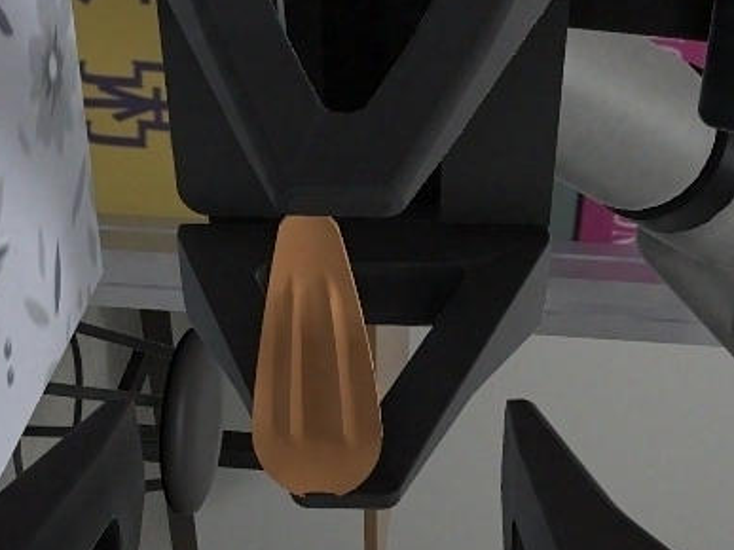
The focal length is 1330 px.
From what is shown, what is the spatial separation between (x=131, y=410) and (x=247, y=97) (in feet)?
0.14

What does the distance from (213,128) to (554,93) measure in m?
0.06

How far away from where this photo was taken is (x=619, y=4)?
25.5 cm

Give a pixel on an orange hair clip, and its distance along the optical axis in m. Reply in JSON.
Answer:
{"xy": [325, 385], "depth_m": 0.175}

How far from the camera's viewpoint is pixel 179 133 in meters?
0.23

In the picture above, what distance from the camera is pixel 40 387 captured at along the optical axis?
0.62 metres

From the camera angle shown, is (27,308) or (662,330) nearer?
(27,308)

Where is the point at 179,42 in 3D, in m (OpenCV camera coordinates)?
(-0.031, -0.039, 0.225)

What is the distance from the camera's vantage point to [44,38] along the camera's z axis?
0.60m

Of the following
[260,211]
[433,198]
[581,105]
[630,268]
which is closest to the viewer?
[260,211]

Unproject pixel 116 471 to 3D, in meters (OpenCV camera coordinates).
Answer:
(-0.028, 0.022, 0.148)

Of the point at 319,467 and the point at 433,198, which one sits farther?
the point at 433,198

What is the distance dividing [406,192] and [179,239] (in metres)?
0.09

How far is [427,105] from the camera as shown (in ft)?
0.54

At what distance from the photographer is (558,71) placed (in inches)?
8.88

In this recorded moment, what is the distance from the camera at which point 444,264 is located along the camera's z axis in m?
0.23

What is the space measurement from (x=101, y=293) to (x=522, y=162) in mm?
558

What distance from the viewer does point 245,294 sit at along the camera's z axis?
0.22m
